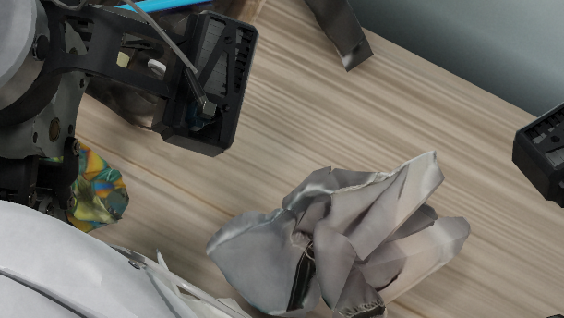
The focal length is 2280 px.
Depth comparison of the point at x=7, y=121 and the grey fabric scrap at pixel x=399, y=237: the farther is the grey fabric scrap at pixel x=399, y=237.
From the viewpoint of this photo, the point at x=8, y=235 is 0.78 m away.
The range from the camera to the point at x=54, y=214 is 1.22 m.
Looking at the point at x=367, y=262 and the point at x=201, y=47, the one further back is the point at x=367, y=262.
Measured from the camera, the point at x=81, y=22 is 1.24 m away.
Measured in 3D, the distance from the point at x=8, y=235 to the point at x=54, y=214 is 0.44 m.
